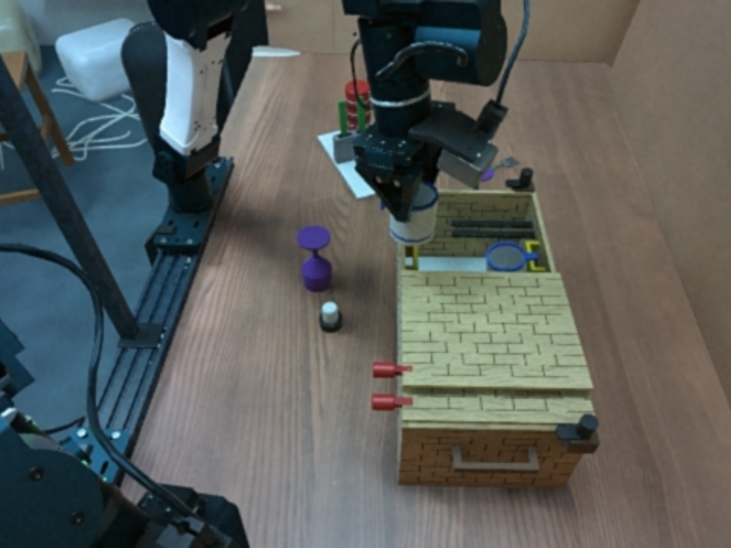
I need to know if the goblet at <312, 282> is closer than 160cm to the camera. Yes or no?
yes
Straight-line distance, the goblet at <312, 282> to the wooden box at <471, 404>? Use centimeters.
around 35cm
How far off is the spot at pixel <43, 481> from whoever took this picture? Use centimeters.
around 25cm
For this image, is the mug at <427, 221> less than 100cm away from the camera? Yes or no?
yes
